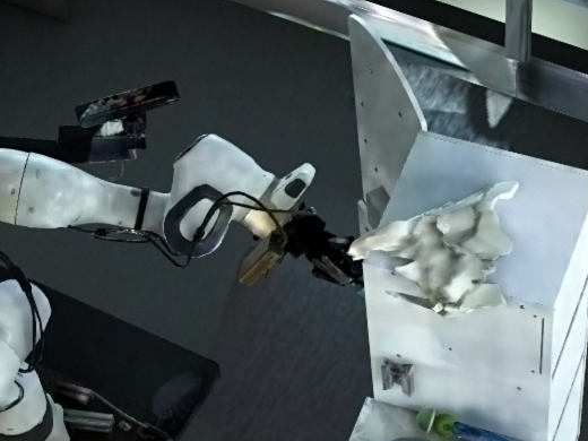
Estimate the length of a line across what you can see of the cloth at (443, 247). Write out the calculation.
Real size ≈ 15.9 cm
Edge pixels: (429, 210), (468, 312)
Size in pixels = √((468 - 429)² + (312 - 210)²) = 109 px
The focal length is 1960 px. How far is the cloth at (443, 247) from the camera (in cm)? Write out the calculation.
Depth = focal length · real size / size in pixels = 1960 · 15.9 / 109 = 285.9 cm
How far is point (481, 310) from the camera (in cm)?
279.4
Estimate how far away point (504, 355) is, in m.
2.87
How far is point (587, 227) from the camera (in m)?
2.89
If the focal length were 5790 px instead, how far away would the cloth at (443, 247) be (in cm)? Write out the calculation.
Depth = focal length · real size / size in pixels = 5790 · 15.9 / 109 = 844.6 cm
